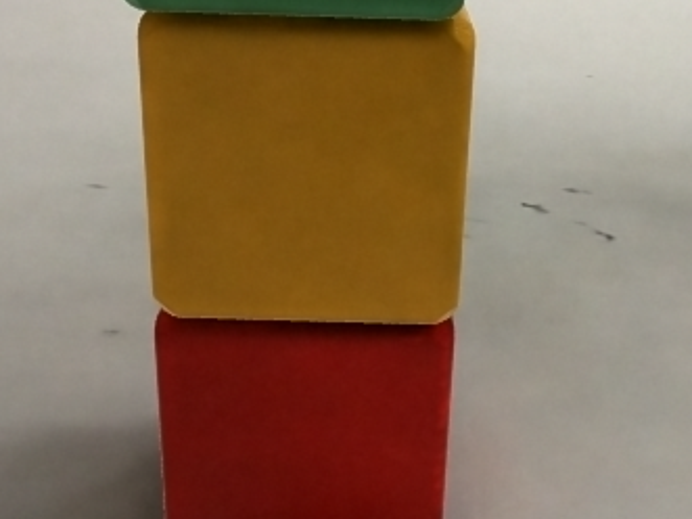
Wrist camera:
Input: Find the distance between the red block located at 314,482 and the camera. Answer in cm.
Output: Approx. 17.1 cm
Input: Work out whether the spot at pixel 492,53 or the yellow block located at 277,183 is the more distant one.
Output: The spot at pixel 492,53
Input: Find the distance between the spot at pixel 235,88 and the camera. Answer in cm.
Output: Approx. 14.2 cm
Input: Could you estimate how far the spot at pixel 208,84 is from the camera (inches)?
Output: Approx. 5.6 in
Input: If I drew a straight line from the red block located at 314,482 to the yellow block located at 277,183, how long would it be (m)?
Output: Approx. 0.054 m
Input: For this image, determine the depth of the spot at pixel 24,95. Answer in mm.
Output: Approx. 451 mm
